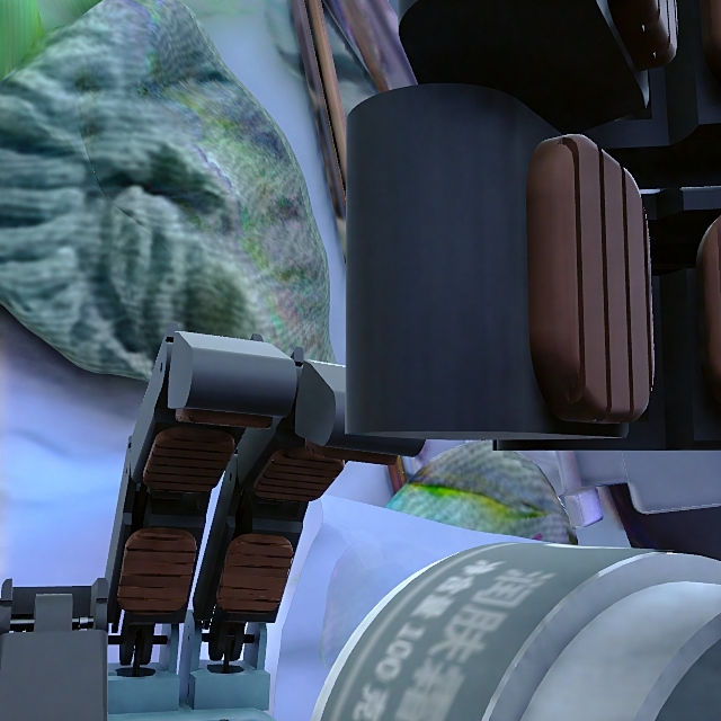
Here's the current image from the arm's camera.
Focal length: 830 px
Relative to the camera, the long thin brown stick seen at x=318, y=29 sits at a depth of 455 millimetres.
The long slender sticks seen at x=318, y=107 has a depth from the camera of 447 millimetres.
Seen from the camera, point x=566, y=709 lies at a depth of 75 millimetres.
